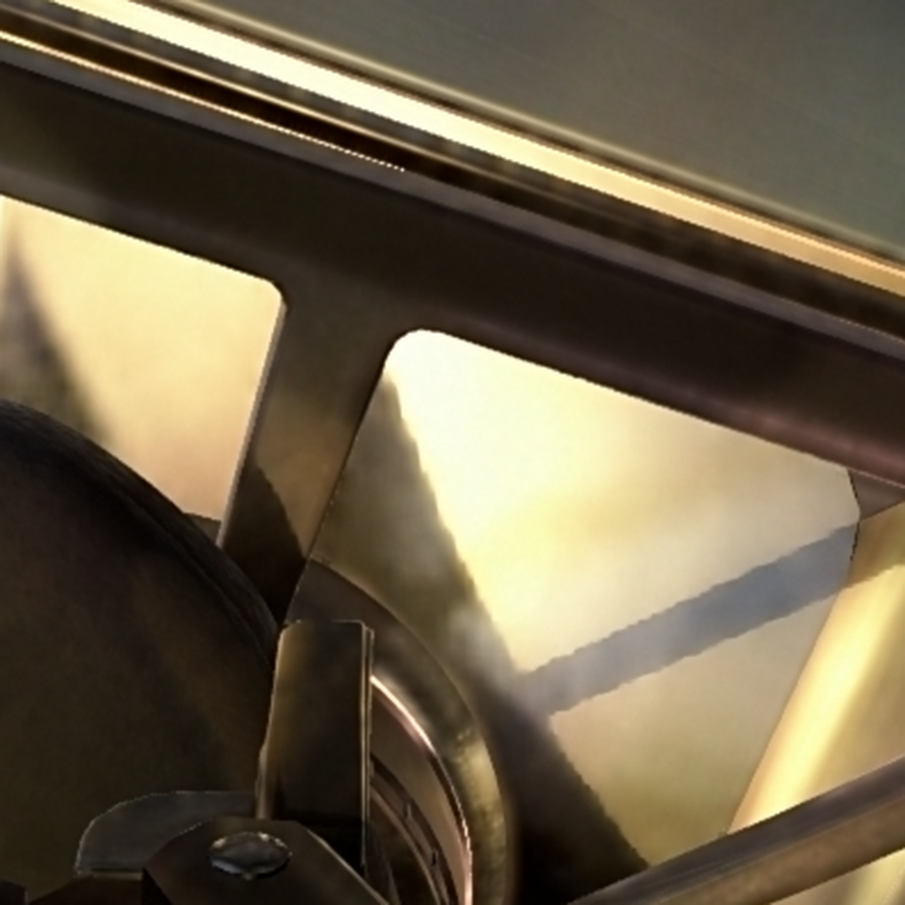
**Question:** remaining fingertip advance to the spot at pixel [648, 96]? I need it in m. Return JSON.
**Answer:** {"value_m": 0.077}

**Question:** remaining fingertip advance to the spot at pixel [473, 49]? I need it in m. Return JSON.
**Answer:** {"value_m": 0.076}

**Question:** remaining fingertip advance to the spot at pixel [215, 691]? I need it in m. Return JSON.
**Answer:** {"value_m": 0.034}

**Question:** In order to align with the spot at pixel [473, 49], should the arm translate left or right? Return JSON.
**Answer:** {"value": "left"}

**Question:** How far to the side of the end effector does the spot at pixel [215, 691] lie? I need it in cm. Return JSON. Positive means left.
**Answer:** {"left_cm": 4.7}

